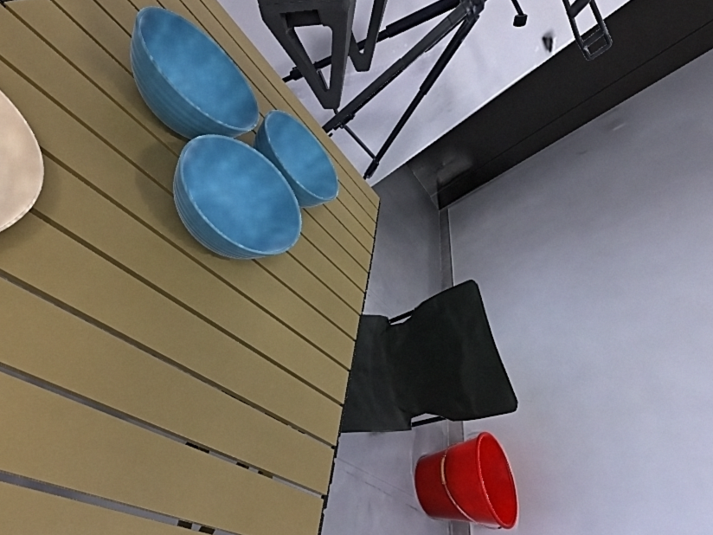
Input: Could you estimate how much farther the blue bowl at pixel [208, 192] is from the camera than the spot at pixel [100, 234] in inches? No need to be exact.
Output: 4 inches
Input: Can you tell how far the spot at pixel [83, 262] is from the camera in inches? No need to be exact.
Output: 11 inches
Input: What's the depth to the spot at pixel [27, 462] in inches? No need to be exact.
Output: 8 inches
